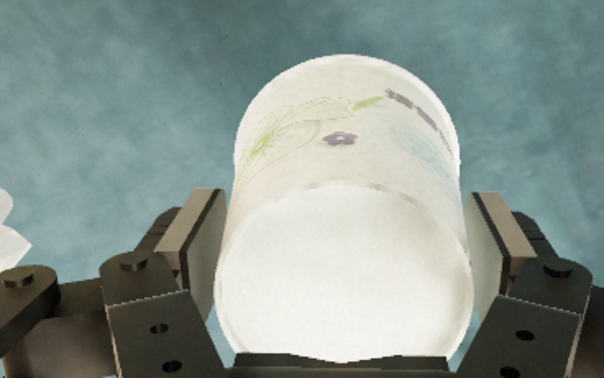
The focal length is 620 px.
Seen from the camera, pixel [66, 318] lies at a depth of 0.108 meters.
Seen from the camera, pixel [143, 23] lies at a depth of 0.250 meters.
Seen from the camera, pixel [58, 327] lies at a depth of 0.109 meters.
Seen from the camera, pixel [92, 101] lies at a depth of 0.263 meters.
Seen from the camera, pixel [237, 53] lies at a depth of 0.251 meters.
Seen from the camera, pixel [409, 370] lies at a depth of 0.086 meters.
